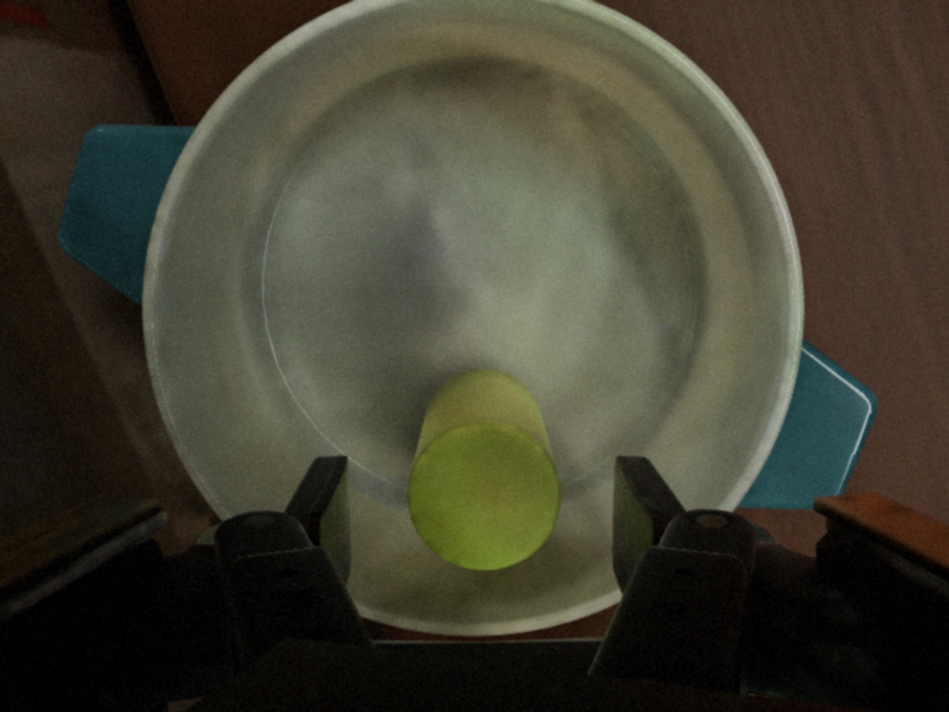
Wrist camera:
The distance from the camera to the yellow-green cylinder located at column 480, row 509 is 19 cm.
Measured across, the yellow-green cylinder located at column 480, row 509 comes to 3 cm.
